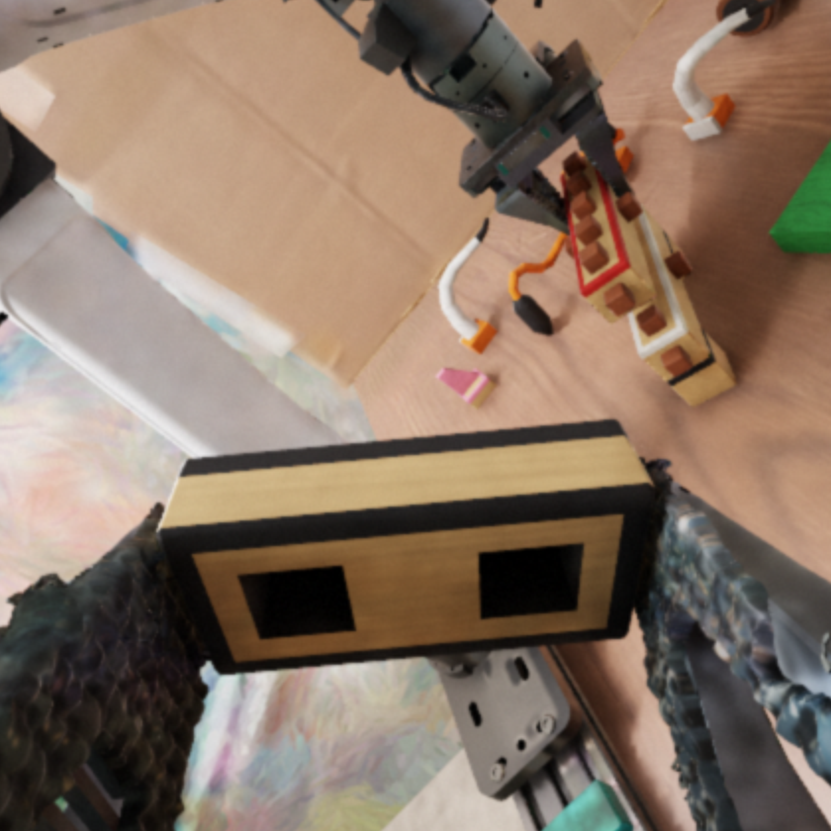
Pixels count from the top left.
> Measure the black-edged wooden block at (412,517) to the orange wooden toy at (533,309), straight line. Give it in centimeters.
52 cm
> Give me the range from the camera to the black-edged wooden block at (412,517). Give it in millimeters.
80 mm
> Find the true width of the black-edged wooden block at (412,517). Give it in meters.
0.03 m
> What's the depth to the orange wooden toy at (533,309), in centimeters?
58 cm
